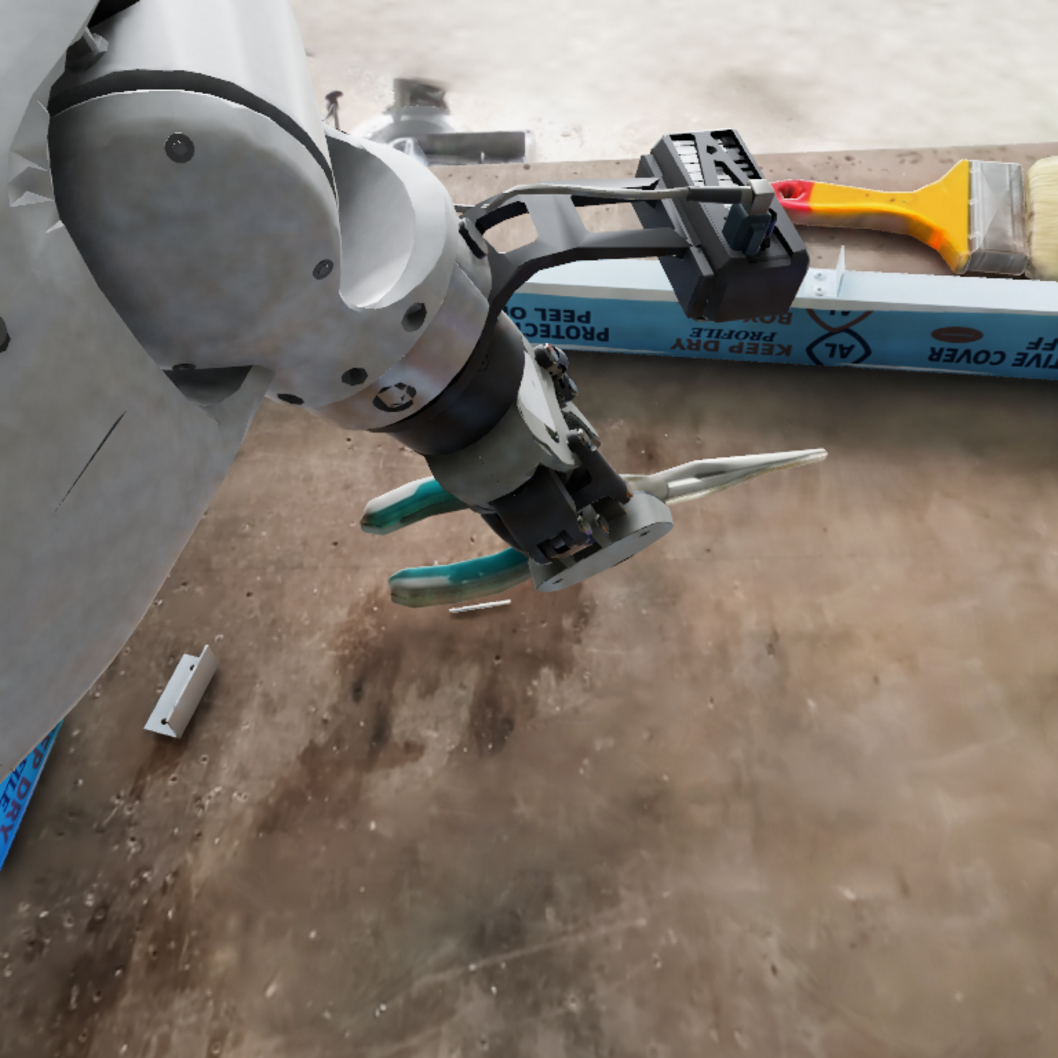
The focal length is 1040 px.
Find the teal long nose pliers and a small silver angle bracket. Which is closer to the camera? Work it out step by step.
Teal long nose pliers: pixel (463, 584), depth: about 42.2 cm
Small silver angle bracket: pixel (185, 683), depth: about 48.9 cm
Compare the depths: 42.2 < 48.9
Closer: teal long nose pliers
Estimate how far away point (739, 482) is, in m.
0.458
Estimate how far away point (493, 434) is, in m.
0.340
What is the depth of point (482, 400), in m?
0.330
